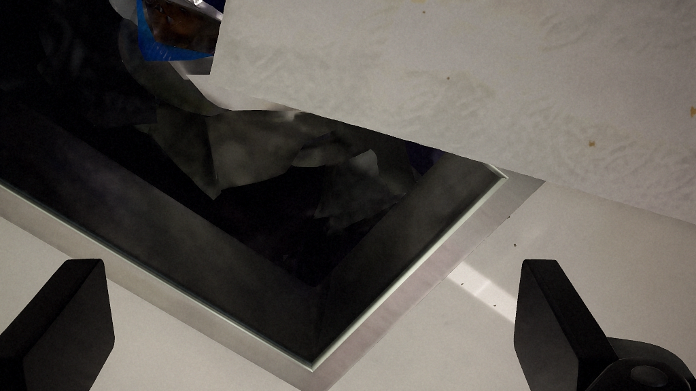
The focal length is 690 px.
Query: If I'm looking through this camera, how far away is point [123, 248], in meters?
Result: Estimated at 0.35 m.
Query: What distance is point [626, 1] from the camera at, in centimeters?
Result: I'd say 29 cm.
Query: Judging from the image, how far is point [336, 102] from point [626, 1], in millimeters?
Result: Best guess: 133 mm.
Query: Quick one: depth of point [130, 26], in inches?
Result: Approximately 19 in.
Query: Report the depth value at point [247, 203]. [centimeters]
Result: Roughly 67 cm.
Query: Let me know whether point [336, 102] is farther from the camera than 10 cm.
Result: yes
